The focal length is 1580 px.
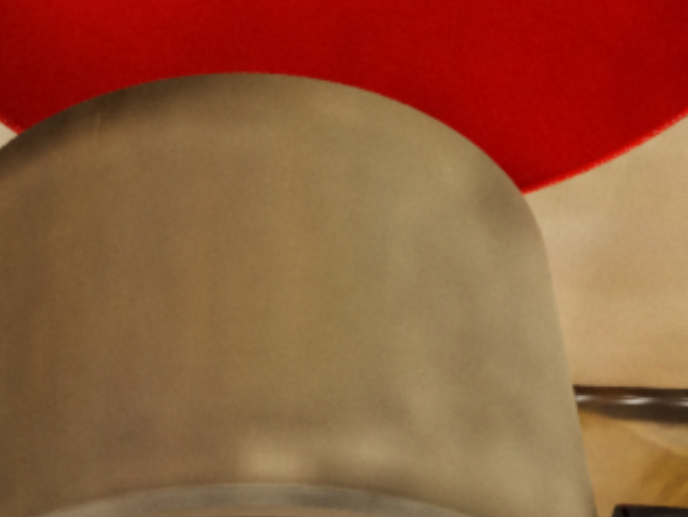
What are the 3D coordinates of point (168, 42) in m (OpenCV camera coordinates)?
(-0.030, -0.036, 0.266)

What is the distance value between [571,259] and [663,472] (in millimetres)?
111

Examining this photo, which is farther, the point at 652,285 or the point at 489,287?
the point at 652,285

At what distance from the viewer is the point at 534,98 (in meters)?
0.260

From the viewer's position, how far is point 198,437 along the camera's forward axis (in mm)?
113

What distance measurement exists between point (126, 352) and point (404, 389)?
2.1 centimetres

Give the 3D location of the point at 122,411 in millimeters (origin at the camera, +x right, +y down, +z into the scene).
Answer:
(-16, 11, 116)

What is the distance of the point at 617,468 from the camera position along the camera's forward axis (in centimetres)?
47.3

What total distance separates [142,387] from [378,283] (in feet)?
0.072

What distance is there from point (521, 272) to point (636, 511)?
2.4 centimetres

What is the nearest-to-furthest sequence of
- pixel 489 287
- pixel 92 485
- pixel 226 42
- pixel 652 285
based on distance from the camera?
1. pixel 92 485
2. pixel 489 287
3. pixel 226 42
4. pixel 652 285

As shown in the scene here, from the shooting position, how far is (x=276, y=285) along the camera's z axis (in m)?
0.124

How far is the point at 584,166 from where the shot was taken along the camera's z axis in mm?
247

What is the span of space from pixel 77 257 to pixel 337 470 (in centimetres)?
3.1

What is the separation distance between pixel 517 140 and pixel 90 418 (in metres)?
0.151

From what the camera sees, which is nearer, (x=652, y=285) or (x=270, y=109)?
(x=270, y=109)

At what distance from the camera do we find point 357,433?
4.54 inches

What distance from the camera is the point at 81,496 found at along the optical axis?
111 mm

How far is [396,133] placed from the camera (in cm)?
14.1

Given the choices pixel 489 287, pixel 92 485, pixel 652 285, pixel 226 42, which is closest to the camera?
pixel 92 485

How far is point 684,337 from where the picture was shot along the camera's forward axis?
16.54 inches

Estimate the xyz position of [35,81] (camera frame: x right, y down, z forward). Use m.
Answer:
(-0.047, -0.027, 0.242)
